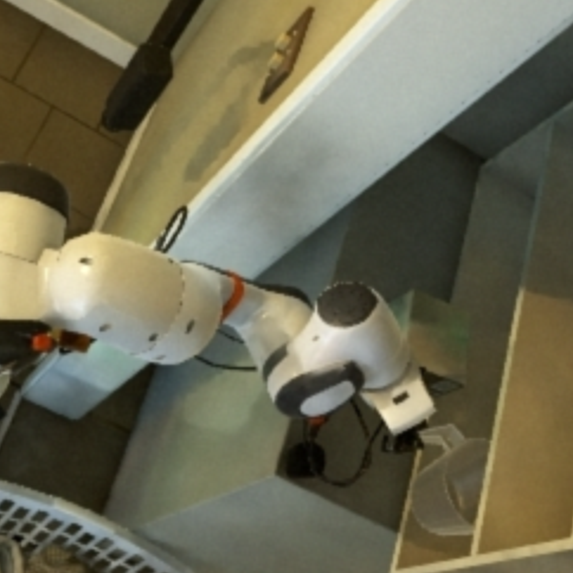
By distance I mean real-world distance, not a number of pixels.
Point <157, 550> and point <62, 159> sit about 0.96 m from each other.
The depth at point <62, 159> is 2.29 m.
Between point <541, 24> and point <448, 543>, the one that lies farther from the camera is point <448, 543>.
